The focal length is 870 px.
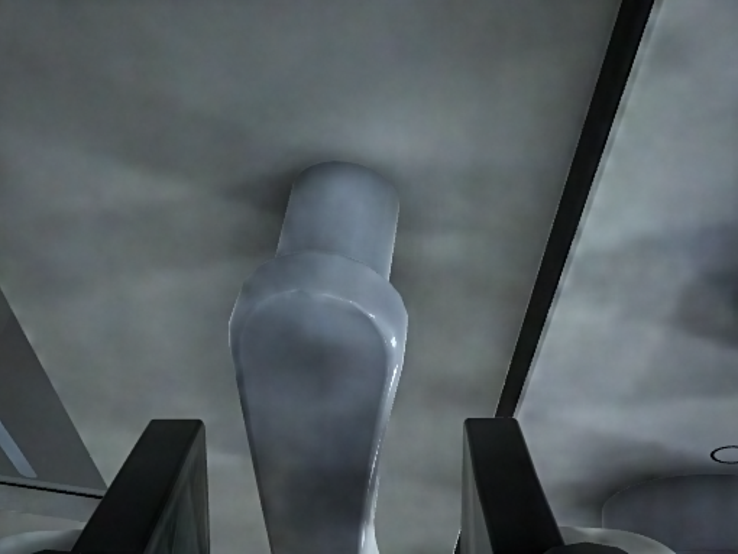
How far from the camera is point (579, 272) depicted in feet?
0.355

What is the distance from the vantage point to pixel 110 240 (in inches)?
4.77

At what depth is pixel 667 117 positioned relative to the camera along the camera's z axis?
8.6 cm

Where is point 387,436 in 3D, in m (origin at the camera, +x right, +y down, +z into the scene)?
(0.003, 0.029, 0.157)

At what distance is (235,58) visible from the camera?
0.092 meters

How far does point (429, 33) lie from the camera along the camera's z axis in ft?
0.282

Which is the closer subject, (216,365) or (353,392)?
(353,392)

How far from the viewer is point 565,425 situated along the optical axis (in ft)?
0.464

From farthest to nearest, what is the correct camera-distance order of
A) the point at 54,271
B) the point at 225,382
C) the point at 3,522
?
the point at 3,522
the point at 225,382
the point at 54,271

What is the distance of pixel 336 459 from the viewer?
0.102m

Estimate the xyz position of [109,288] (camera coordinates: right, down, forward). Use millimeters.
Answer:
(-39, 2, 131)

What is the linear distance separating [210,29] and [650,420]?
0.296 feet

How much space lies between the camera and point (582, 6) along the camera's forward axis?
8.1cm

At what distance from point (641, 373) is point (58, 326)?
92 millimetres

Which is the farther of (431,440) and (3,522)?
(3,522)

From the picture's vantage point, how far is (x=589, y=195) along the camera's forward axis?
9.7cm

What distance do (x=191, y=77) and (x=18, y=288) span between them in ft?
0.190

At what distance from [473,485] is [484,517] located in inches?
0.40

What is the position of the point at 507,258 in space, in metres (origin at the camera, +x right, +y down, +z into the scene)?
(0.018, -0.002, 0.112)

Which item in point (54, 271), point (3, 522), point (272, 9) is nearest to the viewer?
point (272, 9)

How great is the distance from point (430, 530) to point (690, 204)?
0.381ft

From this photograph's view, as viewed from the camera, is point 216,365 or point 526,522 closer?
point 526,522

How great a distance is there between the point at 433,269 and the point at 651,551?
4.5 centimetres
